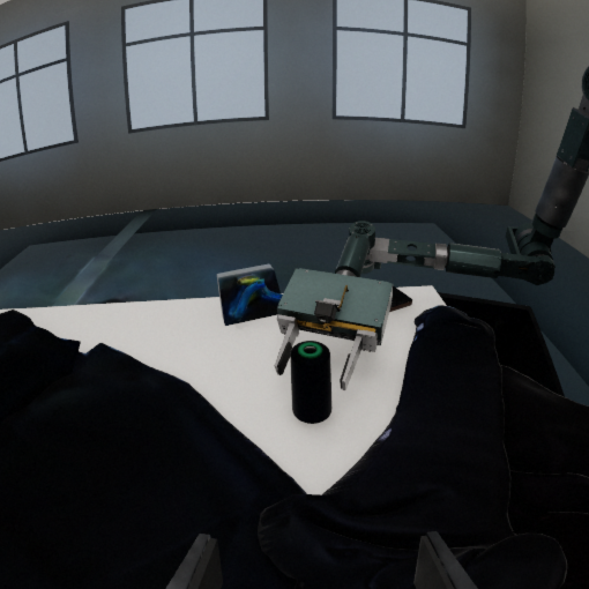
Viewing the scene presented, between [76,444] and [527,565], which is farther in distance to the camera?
[76,444]

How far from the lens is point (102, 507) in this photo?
13.30 inches

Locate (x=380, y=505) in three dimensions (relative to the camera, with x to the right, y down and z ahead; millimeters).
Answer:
(79, 197, 308)

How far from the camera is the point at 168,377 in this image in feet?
1.824

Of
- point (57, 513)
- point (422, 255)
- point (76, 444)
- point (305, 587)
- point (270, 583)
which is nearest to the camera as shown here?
point (305, 587)

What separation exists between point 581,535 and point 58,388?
670 millimetres

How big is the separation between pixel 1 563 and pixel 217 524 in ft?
0.884

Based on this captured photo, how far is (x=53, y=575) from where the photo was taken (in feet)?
0.856

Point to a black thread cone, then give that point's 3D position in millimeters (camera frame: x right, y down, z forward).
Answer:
(311, 410), at (21, 150, 471)

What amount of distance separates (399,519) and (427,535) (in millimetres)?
213

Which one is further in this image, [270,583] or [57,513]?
[57,513]

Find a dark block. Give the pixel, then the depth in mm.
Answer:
[259,293], 716 mm

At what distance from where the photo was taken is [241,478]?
404mm

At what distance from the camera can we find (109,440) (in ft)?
1.315

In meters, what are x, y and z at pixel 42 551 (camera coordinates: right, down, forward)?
(-0.280, 0.278, 0.279)

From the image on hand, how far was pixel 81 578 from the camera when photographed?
0.878 feet

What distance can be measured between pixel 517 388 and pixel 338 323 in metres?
0.286

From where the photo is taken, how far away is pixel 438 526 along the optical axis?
0.271 metres

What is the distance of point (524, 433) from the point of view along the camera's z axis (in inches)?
14.65
